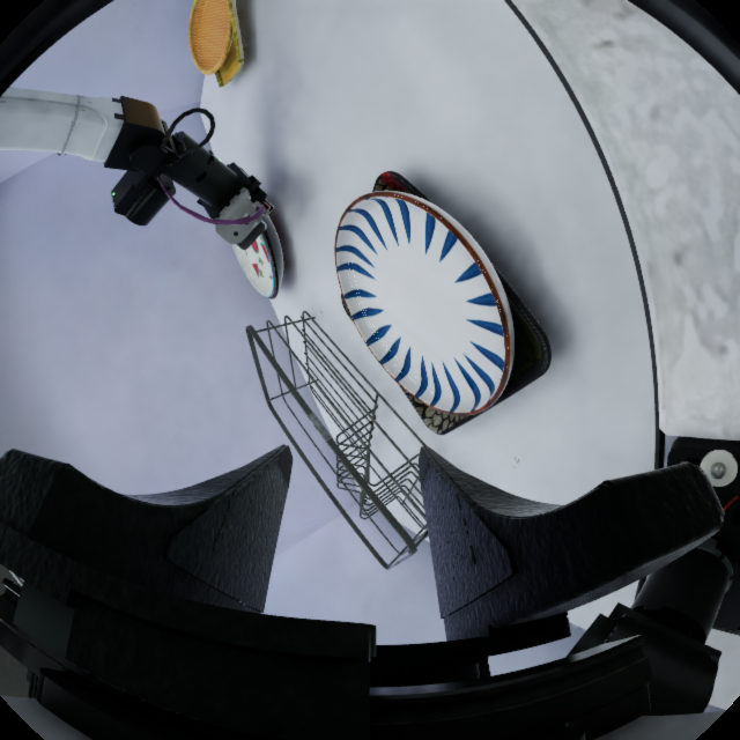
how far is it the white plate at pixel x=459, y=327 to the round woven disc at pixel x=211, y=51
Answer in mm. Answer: 611 mm
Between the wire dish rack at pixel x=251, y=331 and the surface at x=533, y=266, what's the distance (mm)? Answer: 398 mm
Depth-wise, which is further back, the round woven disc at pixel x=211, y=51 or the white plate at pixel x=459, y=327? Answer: the round woven disc
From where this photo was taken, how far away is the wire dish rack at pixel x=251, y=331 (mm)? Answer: 479 mm
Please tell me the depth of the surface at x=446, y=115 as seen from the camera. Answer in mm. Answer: 187 mm
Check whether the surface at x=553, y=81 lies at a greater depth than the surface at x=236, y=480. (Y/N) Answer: Y
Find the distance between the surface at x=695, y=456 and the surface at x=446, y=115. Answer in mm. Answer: 268 mm
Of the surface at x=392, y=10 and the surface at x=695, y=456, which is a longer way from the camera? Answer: the surface at x=392, y=10
